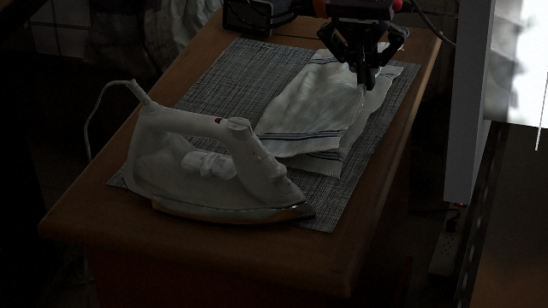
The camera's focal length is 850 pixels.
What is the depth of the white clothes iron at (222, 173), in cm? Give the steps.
True size ≈ 24.4 cm
Endpoints: (131, 141), (311, 205)
Apparent size = √((311 − 131)² + (205 − 141)²) = 191 px
Depth = focal length × true size / apparent size = 850 × 24.4 / 191 = 108.6 cm
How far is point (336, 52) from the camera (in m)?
1.217
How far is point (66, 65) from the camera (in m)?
2.046
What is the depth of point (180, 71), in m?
1.418
